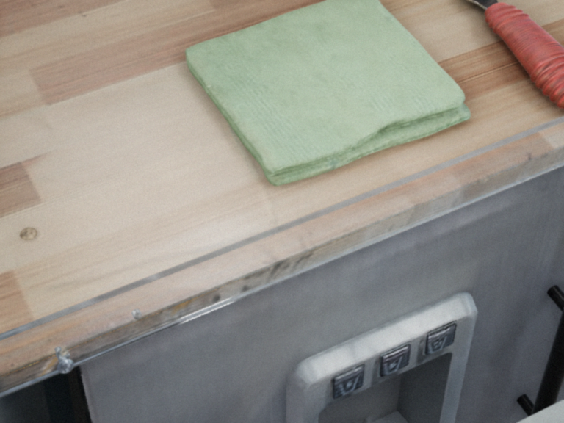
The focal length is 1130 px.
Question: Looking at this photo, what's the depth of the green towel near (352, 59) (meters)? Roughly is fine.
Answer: 0.56 m.

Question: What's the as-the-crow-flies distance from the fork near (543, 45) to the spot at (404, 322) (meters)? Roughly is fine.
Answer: 0.16 m.

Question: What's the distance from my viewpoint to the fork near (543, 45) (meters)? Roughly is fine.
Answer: 0.55 m.

